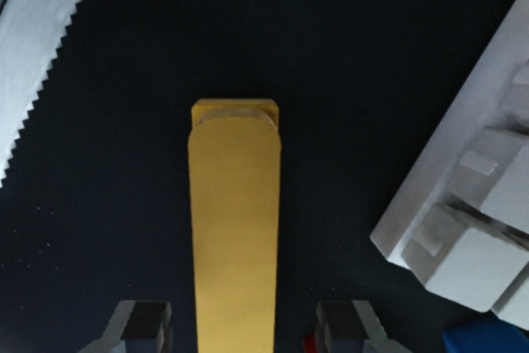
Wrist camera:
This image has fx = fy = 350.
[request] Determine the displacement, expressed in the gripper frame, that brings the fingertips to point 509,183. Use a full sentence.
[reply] Using the gripper's own axes, the move from the fingertips to point 509,183 is 8.3 centimeters to the right, 4.0 centimeters up and 1.2 centimeters forward.
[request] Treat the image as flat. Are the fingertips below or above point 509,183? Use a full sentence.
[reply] The fingertips appear below point 509,183 in the image.
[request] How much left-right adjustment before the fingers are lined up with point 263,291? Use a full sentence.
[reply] The side offset from the fingertips to point 263,291 works out to 0.7 centimeters to the right.
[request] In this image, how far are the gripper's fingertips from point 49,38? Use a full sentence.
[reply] Measured at the fingertips, my distance to point 49,38 is 12.5 centimeters.
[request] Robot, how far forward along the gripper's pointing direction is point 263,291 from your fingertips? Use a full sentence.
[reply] In the pointing direction, the distance still to close between the jaws and point 263,291 is 1.5 centimeters.
